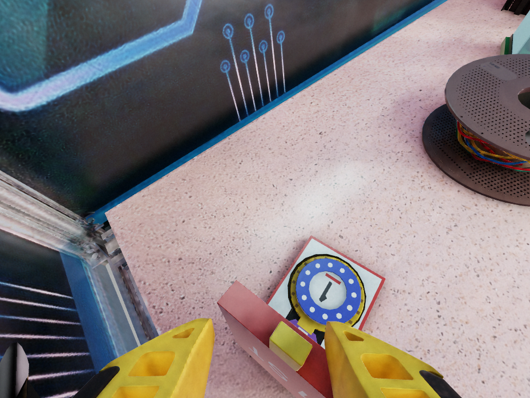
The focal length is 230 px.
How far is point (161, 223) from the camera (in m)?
0.310
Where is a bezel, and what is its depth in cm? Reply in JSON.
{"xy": [301, 292], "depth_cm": 22.0}
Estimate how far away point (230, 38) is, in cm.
32.1
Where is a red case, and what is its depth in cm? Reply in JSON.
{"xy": [274, 350], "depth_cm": 10.4}
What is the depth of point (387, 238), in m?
0.264
